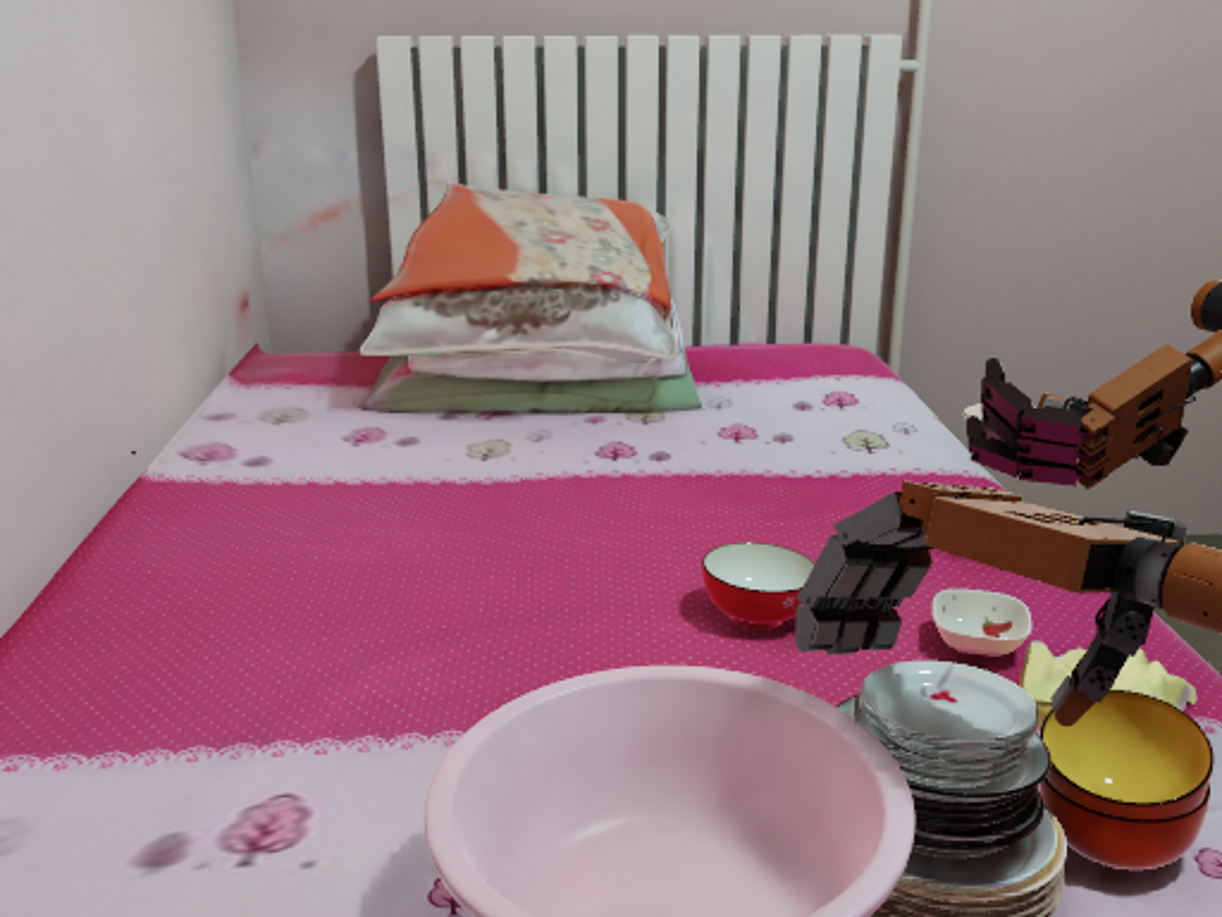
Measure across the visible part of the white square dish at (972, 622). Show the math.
Actual size: about 10.0 cm
Edge pixels: (935, 623), (1030, 623)
Size in the image = 1030 - 935 = 95 px
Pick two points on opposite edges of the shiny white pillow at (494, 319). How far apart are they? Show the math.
Actual size: about 49.4 cm
Edge pixels: (377, 317), (668, 322)
Size in the image = sqrt((668 - 377)^2 + (322 - 317)^2) = 291 px
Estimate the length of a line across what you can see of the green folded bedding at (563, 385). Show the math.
Actual size: about 56.5 cm
Edge pixels: (375, 385), (694, 385)
Size in the image = 694 - 375 = 319 px
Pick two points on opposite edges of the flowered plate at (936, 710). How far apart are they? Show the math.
Actual size: about 13.7 cm
Edge pixels: (863, 705), (1035, 705)
Size in the image = 1035 - 863 = 172 px
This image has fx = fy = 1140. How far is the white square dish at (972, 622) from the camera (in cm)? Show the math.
Depth = focal length * actual size / size in the image = 1140 * 10.0 / 95 = 120.0 cm
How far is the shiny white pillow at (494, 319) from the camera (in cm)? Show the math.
Depth = focal length * actual size / size in the image = 1140 * 49.4 / 291 = 193.5 cm
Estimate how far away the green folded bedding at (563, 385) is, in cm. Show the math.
Depth = focal length * actual size / size in the image = 1140 * 56.5 / 319 = 201.9 cm
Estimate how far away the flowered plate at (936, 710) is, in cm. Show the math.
Depth = focal length * actual size / size in the image = 1140 * 13.7 / 172 = 90.8 cm
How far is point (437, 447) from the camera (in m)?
1.86
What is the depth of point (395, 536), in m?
1.53
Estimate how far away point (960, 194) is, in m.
2.47
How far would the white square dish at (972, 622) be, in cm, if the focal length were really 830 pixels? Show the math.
Depth = focal length * actual size / size in the image = 830 * 10.0 / 95 = 87.4 cm
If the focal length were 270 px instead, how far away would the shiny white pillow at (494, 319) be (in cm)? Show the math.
Depth = focal length * actual size / size in the image = 270 * 49.4 / 291 = 45.8 cm
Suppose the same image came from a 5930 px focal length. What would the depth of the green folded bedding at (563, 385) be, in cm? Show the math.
Depth = focal length * actual size / size in the image = 5930 * 56.5 / 319 = 1050.3 cm
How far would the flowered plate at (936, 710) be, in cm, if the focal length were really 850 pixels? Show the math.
Depth = focal length * actual size / size in the image = 850 * 13.7 / 172 = 67.7 cm
